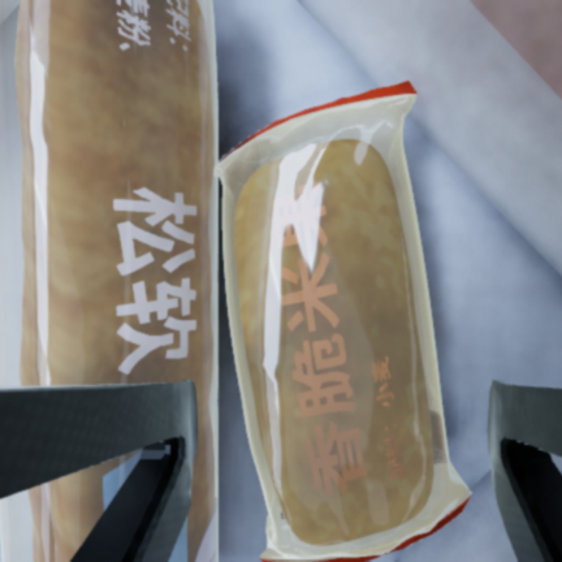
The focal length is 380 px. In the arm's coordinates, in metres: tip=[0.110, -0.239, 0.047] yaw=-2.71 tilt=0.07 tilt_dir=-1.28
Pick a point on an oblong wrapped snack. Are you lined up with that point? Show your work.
Oblong wrapped snack: pixel (340, 200)
Spot straight below the gripper: (338, 403)
Error right in the image ≈ 0.000 m
Error up in the image ≈ 0.042 m
Image right, in the arm's axes = (cos(yaw), sin(yaw)) = (cos(-2.71), sin(-2.71)) = (-0.908, -0.418)
Image up, in the arm's axes = (-sin(yaw), cos(yaw)) = (0.418, -0.908)
Move = error right * image right + error up * image up = 0.000 * (-0.908, -0.418) + 0.042 * (0.418, -0.908) = (0.018, -0.038) m
Target = tip + move = (0.110, -0.239) + (0.018, -0.038) = (0.128, -0.277) m
Length of the move = sqrt(0.018^2 + (-0.038)^2) = 0.042 m
Lined up (within 0.02 m)? 0.042 >= 0.02, so no
